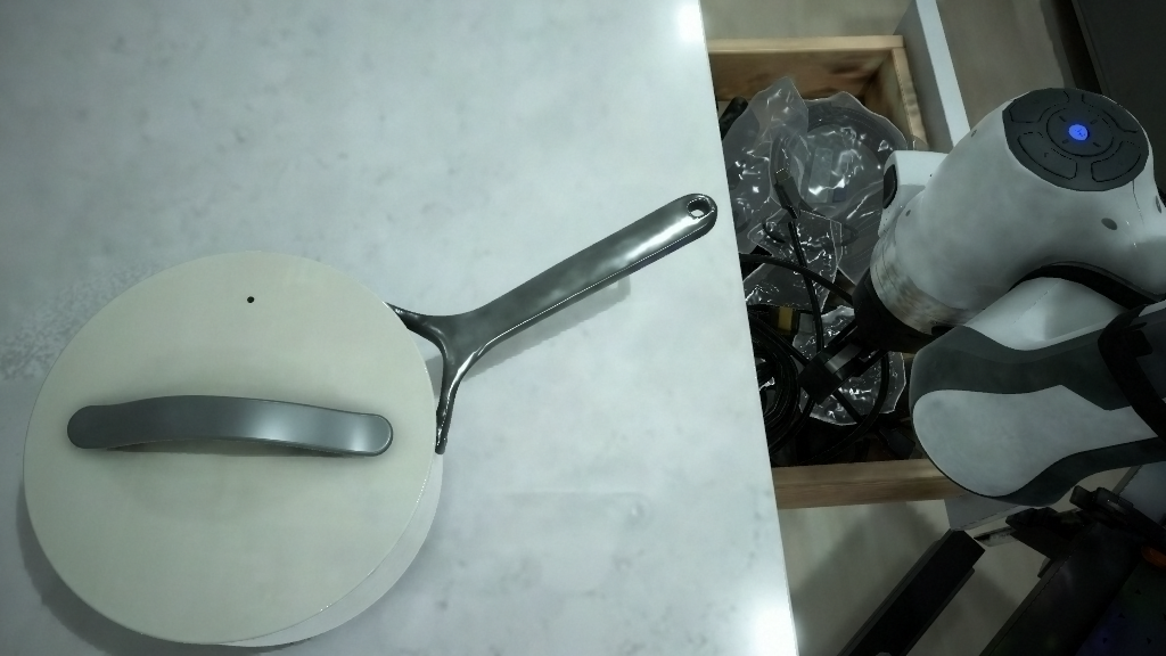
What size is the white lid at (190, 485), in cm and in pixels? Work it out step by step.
Physical span ≈ 20.2 cm
Opposite edges: (79, 597), (380, 297)
Span in the image = √((380 − 79)² + (597 − 297)²) = 425 px
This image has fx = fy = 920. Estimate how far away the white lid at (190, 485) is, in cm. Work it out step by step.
Depth = focal length × physical span / span in the image = 920 × 20.2 / 425 = 43.7 cm
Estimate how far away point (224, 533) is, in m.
0.447
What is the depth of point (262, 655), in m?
0.537
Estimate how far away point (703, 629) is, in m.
0.556
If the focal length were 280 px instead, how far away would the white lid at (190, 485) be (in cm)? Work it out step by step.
Depth = focal length × physical span / span in the image = 280 × 20.2 / 425 = 13.3 cm
